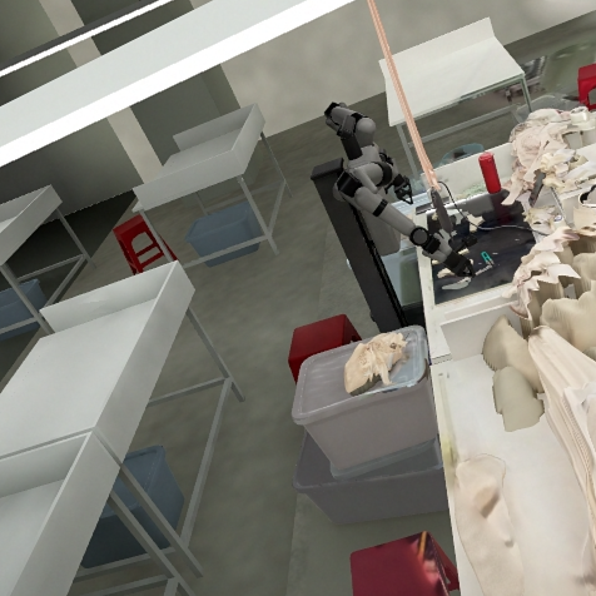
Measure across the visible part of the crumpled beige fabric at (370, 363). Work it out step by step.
Real size ≈ 21.8 cm
Edges: (344, 371), (401, 355)
Size in pixels = √((401 - 344)² + (371 - 355)²) = 59 px
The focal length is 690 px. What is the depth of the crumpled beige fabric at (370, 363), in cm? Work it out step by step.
Depth = focal length · real size / size in pixels = 690 · 21.8 / 59 = 254.9 cm
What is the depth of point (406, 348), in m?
2.617
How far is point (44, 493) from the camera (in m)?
2.455
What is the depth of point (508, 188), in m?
3.046
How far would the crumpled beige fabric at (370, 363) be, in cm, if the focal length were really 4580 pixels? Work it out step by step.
Depth = focal length · real size / size in pixels = 4580 · 21.8 / 59 = 1692.3 cm
